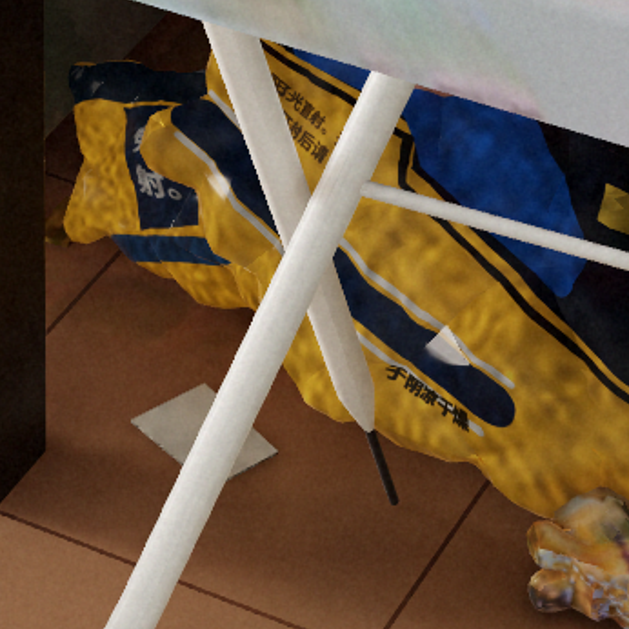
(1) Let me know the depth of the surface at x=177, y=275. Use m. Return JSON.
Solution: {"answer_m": 1.94}
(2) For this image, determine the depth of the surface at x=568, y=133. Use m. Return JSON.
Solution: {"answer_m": 1.79}
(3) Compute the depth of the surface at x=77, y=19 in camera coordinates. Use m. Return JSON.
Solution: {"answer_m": 2.05}
